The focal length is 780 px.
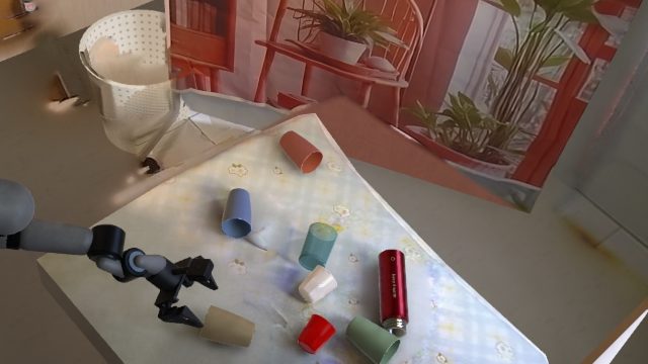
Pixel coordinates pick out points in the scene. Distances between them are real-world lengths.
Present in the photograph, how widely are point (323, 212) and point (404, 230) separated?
202mm

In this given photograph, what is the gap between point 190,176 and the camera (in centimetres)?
192.4

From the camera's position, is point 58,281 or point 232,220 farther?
point 232,220

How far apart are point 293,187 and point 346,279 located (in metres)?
0.29

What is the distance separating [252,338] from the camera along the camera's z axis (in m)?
1.67

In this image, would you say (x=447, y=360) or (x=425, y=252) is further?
(x=425, y=252)

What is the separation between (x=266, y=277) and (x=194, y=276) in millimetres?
313

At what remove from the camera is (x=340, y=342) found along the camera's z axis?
1687 millimetres

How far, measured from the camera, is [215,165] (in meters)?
1.96

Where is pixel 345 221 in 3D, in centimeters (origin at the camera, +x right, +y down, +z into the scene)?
(5.3, 9.7, 189.5)

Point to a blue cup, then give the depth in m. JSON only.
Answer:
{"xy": [242, 223], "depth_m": 1.848}

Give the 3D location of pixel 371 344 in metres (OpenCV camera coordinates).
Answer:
(0.098, 0.339, 1.628)

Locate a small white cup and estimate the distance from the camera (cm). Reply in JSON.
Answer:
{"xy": [313, 283], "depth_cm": 171.1}

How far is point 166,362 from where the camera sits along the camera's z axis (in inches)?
63.29

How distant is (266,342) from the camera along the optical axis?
1.67 meters

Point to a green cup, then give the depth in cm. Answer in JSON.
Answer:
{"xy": [380, 352], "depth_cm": 161.6}

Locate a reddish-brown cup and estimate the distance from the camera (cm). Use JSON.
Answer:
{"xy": [292, 148], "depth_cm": 195.4}

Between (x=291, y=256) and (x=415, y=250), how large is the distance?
301mm

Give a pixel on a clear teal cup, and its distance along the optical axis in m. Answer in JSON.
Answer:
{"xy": [312, 252], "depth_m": 1.749}

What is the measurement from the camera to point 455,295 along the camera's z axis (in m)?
1.80

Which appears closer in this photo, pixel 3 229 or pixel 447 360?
pixel 3 229

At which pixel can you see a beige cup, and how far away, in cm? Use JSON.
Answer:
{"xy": [224, 333], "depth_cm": 160.8}

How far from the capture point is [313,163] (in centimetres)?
199.1
